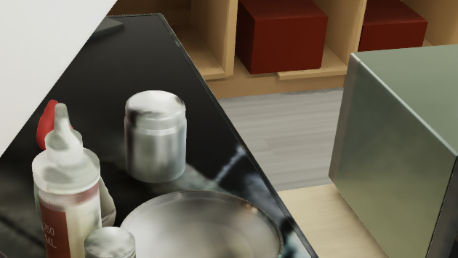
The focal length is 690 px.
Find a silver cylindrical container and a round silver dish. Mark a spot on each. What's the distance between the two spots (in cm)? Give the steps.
Silver cylindrical container: at (151, 130), depth: about 65.7 cm
Round silver dish: at (180, 235), depth: about 61.6 cm
Offset in the image plane: about 10.4 cm
Depth offset = 65.7 - 61.6 = 4.1 cm
Total distance = sqrt(offset in the image plane^2 + depth offset^2) = sqrt(10.4^2 + 4.1^2) = 11.2 cm
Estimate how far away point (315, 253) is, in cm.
63.0
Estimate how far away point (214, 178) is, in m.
0.71
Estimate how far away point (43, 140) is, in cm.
69.9
